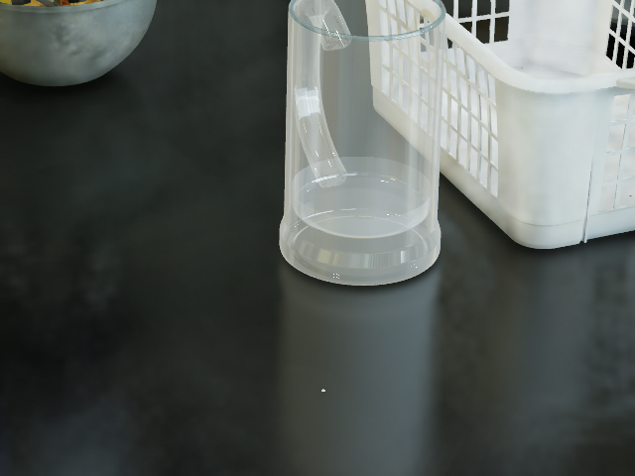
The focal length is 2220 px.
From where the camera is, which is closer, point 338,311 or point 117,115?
point 338,311

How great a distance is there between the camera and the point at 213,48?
1.547m

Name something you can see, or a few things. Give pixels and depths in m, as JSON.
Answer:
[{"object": "clear mug", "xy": [338, 220], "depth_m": 1.230}]

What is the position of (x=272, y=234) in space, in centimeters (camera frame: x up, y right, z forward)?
(0.2, -2.7, 130.1)

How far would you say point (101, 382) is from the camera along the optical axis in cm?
115.2

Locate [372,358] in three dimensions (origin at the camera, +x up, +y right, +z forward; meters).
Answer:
(-0.064, 0.029, 1.178)

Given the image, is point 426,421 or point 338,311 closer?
point 426,421

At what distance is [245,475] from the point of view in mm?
1078

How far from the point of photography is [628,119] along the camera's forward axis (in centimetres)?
126.1

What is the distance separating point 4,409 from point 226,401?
0.113 m

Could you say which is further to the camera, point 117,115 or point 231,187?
point 117,115

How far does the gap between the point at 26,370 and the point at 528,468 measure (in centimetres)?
27.0

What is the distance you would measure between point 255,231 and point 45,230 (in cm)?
12.3

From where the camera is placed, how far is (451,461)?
1092 millimetres

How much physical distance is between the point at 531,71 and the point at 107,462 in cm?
54.5

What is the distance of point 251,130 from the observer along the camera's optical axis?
4.686 feet

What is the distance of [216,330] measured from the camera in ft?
3.941

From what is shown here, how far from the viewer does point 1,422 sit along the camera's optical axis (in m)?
1.116
